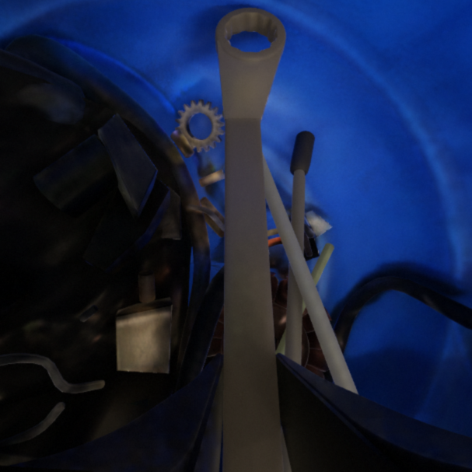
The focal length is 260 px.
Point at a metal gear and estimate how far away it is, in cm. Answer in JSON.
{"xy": [191, 111], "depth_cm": 21.8}
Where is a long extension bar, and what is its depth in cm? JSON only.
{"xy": [303, 270], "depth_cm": 15.2}
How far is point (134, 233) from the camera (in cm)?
12.7
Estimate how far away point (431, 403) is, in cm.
17.9
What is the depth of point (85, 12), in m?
0.156
